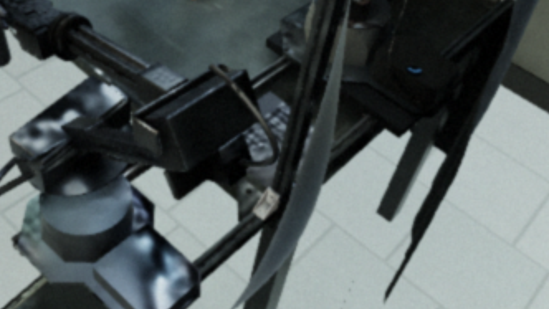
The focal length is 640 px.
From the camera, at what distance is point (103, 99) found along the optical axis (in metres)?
0.719

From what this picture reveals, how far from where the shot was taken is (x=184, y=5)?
110.8 centimetres

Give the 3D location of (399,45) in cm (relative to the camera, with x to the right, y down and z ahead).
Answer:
(19.3, -17.0, 99.1)

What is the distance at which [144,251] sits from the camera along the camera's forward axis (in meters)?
0.725

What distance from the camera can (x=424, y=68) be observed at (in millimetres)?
962

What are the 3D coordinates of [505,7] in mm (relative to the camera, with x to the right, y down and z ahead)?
(438, -280, 1218)

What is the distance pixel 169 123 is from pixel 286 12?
2.347 ft

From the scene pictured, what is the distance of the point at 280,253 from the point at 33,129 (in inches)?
11.74

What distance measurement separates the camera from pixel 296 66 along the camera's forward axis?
3.356ft

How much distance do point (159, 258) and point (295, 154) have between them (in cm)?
19.7

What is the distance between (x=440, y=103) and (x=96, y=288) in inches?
22.57

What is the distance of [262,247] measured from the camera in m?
1.112

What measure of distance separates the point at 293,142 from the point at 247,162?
245 millimetres

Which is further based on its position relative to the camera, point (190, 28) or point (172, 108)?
point (190, 28)

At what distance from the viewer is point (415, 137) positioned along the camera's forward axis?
5.209ft

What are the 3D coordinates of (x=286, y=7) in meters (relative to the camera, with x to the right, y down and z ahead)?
(0.022, -0.267, 1.149)

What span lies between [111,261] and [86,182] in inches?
3.63

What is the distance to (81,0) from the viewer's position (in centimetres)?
107.6

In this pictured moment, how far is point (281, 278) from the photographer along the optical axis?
1.184m
